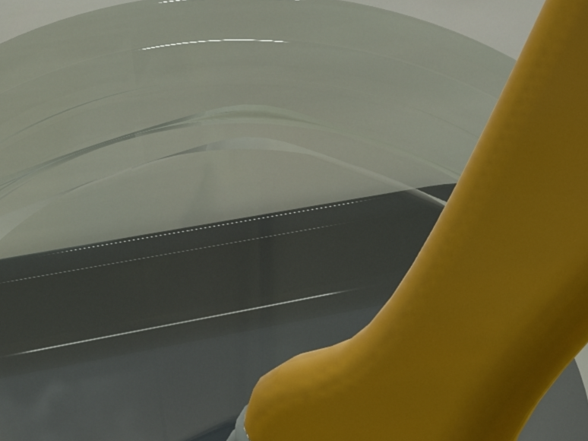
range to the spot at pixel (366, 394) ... 5.3 cm
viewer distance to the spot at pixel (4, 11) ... 25.5 cm
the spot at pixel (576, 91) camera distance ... 3.9 cm
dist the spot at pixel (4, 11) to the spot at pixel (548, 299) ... 25.2 cm
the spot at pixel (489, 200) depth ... 4.3 cm
